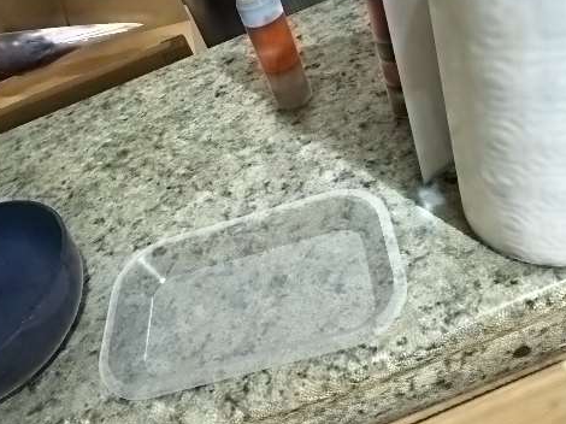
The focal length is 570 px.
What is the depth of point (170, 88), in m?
0.68
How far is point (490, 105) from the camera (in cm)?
30.0
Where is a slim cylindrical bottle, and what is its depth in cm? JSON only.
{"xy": [289, 94], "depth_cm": 56.5}
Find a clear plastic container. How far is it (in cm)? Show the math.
Position in the image: (357, 275)
Edge pixels: (103, 331), (399, 253)
Apparent size = sqrt((399 - 103)^2 + (331 - 253)^2) = 306 px
Actual size ≈ 22.3 cm
Distance from the camera = focal length * actual size / apparent size = 570 * 22.3 / 306 = 41.5 cm
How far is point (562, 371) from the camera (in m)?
0.41
